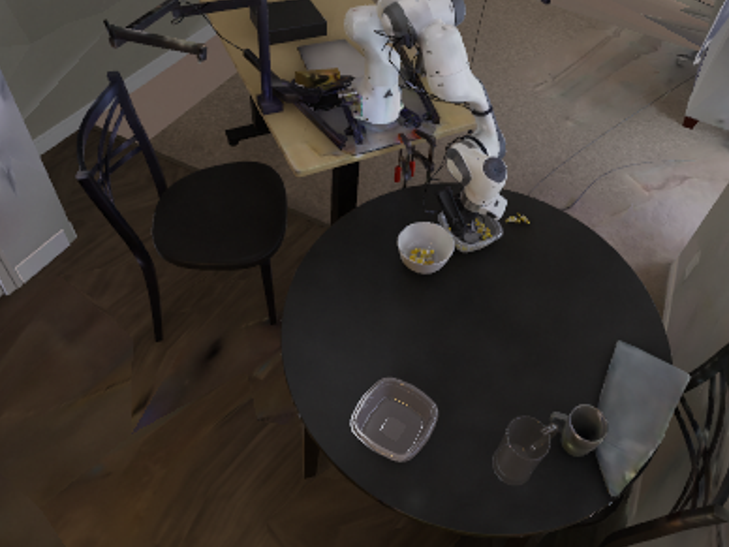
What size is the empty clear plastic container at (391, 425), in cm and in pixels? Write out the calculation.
Real span ≈ 18.0 cm
Edge pixels: (358, 400), (429, 436)
Span in pixels = √((429 − 358)² + (436 − 400)²) = 80 px
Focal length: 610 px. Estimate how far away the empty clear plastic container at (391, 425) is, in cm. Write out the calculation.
Depth = focal length × real span / span in pixels = 610 × 18.0 / 80 = 137.2 cm
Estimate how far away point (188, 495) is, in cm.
192.7
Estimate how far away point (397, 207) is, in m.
1.910
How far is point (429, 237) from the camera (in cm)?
180.2
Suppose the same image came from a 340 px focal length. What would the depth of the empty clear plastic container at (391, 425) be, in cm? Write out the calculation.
Depth = focal length × real span / span in pixels = 340 × 18.0 / 80 = 76.5 cm
